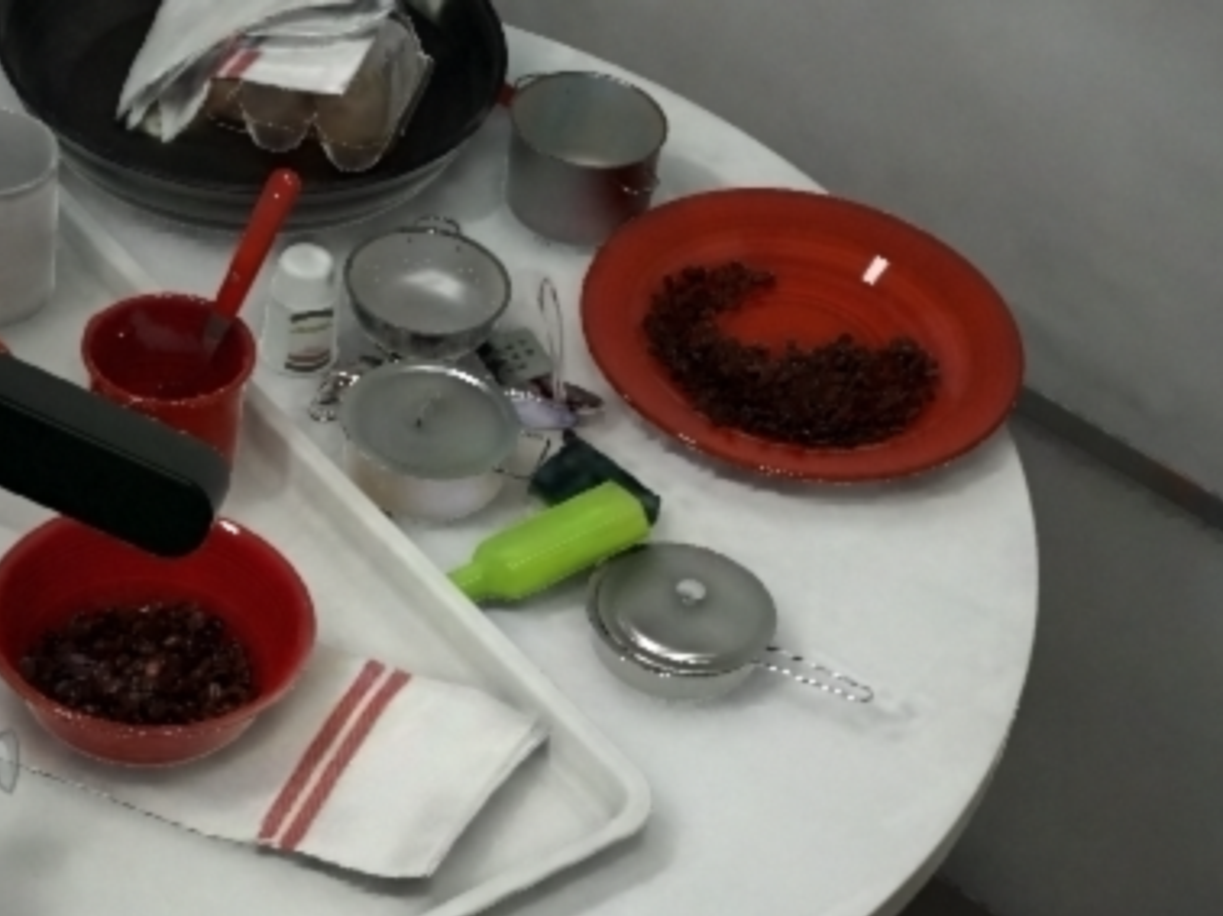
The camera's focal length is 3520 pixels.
Q: the steel pot near (596, 124), width
A: 9 centimetres
Q: Which is the more faraway one, the red plate near (816, 260) or the red bowl near (276, 639)?
A: The red plate
Q: what is distance of the steel pot near (596, 124) to the camera
A: 214 centimetres
